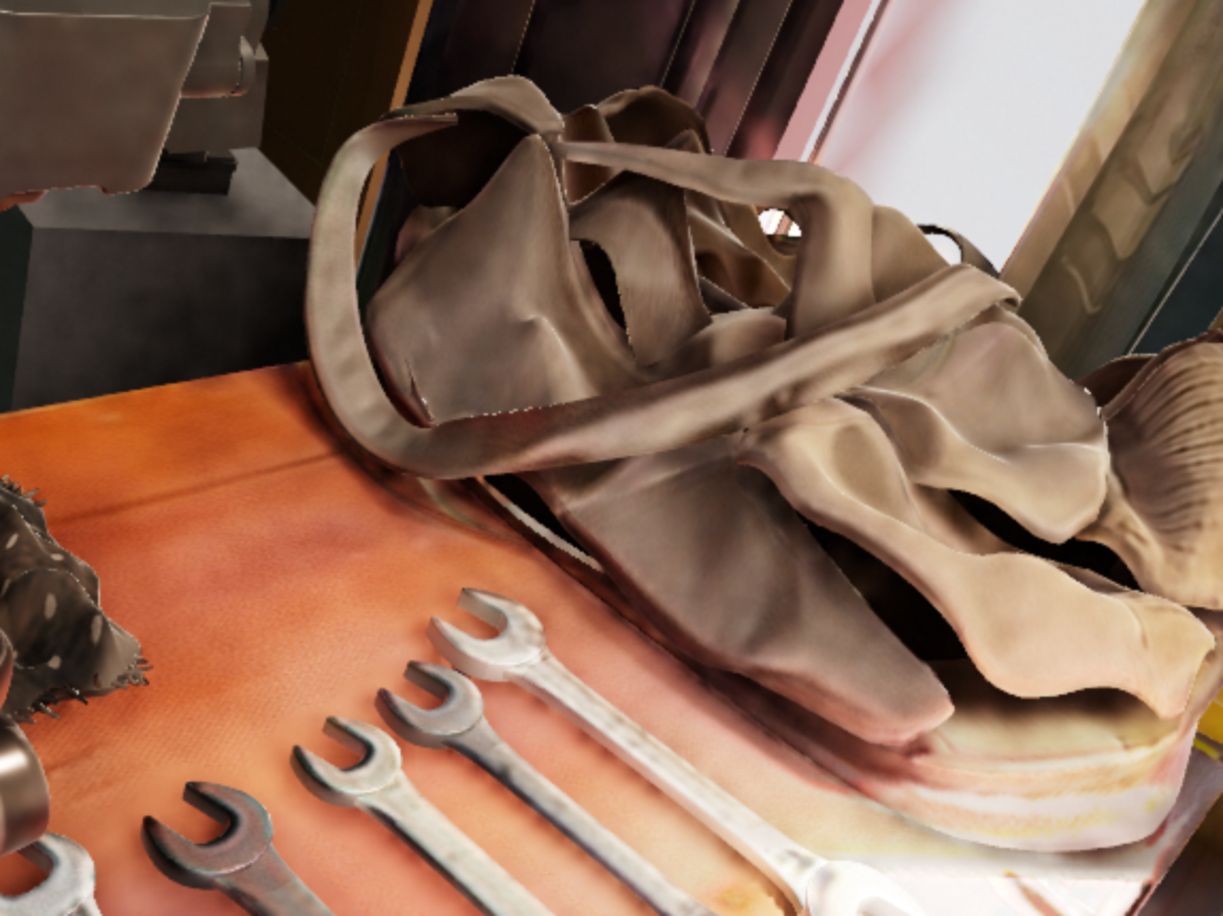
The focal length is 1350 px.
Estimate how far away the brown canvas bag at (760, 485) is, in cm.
44.0
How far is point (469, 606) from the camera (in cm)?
41.0
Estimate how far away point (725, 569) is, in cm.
41.7
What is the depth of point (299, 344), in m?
0.630
